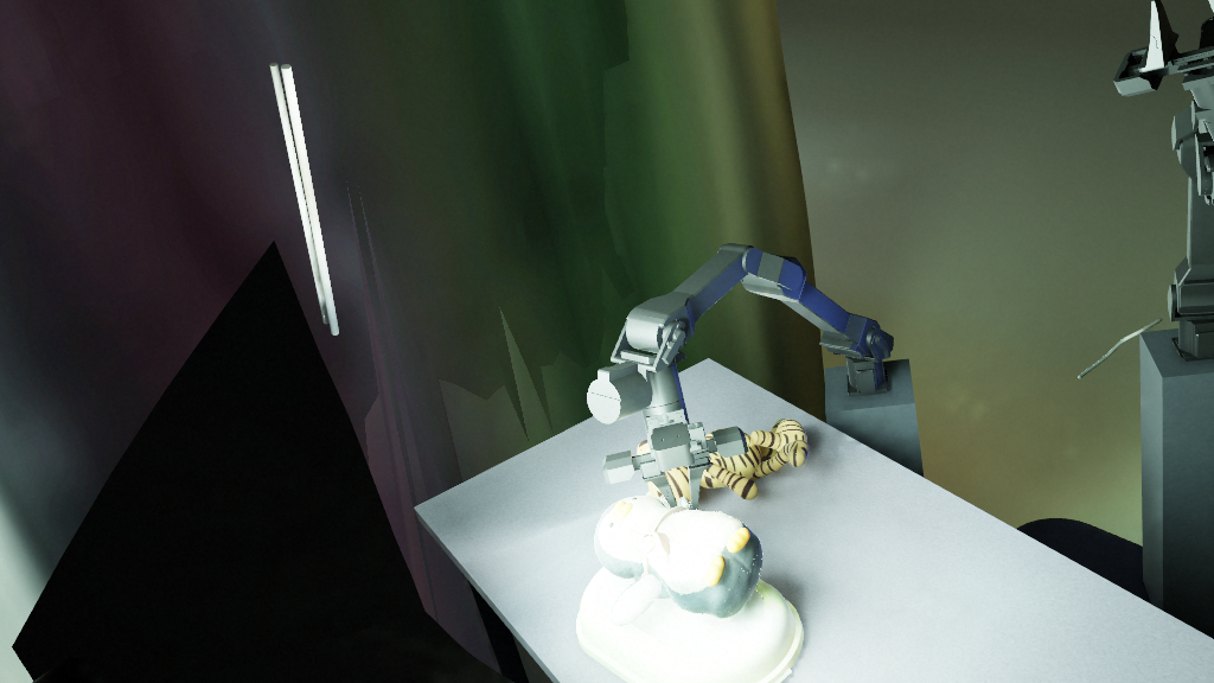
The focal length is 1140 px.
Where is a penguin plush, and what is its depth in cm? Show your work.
Location: (660, 567)
Endpoints: (601, 563), (762, 550)
Size in pixels = √((762 − 601)² + (563 − 550)²) = 162 px
Actual size ≈ 20.5 cm
Distance = focal length × actual size / size in pixels = 1140 × 20.5 / 162 = 144.3 cm
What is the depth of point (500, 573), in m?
1.650
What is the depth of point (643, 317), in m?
1.436
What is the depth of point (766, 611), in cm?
138.0
